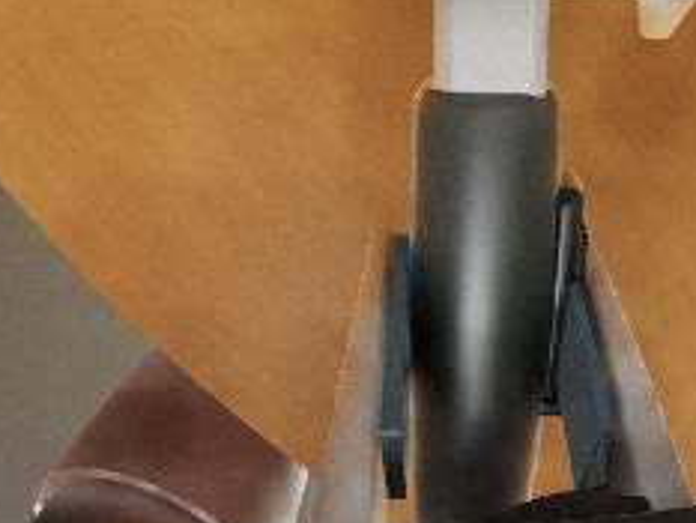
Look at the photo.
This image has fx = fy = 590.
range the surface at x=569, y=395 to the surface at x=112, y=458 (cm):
32.1
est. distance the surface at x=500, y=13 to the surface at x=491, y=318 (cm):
4.8
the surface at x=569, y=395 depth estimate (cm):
9.3
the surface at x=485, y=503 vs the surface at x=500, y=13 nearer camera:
surface at x=500, y=13
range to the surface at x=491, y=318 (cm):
9.2
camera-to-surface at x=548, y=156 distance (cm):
8.3
